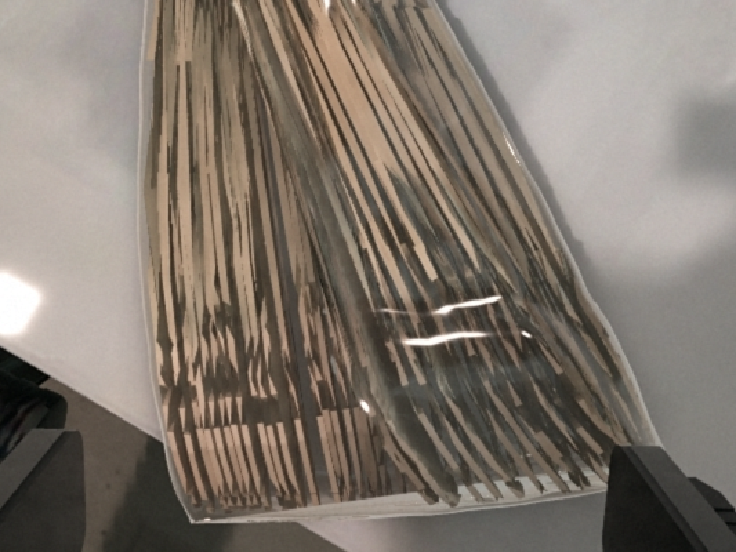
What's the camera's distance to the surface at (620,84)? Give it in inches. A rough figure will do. Looks like 13 in.
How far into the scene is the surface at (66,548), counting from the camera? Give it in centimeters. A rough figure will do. That's 14 cm.
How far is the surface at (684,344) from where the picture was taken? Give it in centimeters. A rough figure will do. About 33 cm.
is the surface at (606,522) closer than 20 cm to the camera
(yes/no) yes
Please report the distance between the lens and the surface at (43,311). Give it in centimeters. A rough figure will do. The camera is 32 cm from the surface at (43,311).
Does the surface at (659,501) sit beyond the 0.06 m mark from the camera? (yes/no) yes
